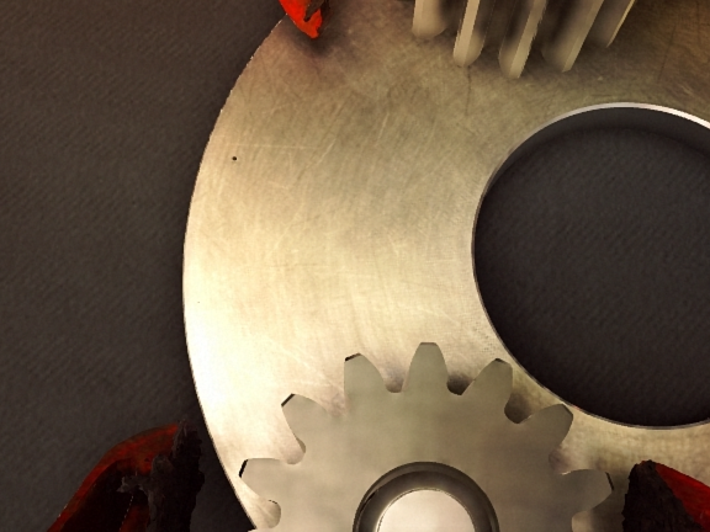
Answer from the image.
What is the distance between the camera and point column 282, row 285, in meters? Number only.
0.123
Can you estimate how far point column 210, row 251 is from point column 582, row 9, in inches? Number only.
2.5
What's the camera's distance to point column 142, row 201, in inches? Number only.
5.4
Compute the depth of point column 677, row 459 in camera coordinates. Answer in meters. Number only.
0.116
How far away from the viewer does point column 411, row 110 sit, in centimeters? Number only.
13.2
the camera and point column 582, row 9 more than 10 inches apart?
no
